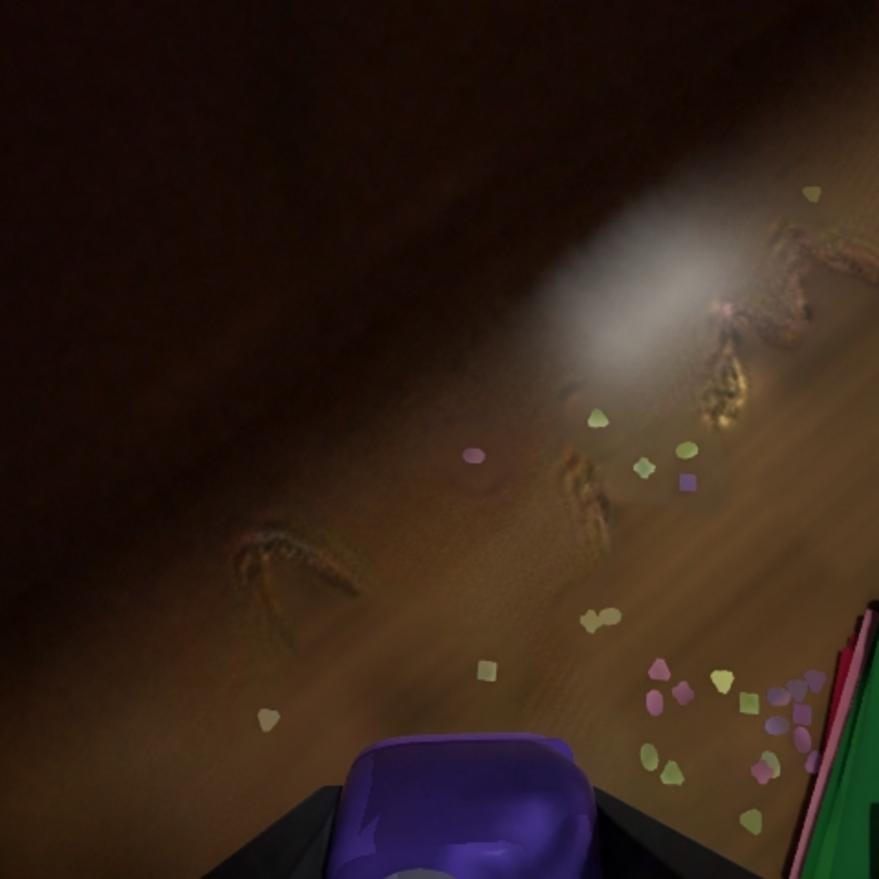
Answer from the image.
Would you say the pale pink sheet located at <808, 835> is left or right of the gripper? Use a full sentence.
To center on the pale pink sheet located at <808, 835>, the arm must translate right.
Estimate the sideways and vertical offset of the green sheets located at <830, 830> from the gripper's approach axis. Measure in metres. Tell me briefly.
Go 0.090 metres right and 0.043 metres down.
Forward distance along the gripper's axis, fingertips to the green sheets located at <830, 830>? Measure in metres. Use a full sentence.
The gripper's remaining advance to be level with the green sheets located at <830, 830> is 0.059 metres.
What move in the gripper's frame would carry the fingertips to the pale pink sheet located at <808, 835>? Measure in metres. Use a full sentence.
Move the gripper 0.087 metres right, 0.046 metres down and 0.061 metres forward.
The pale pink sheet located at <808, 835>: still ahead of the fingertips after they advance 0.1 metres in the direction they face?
no
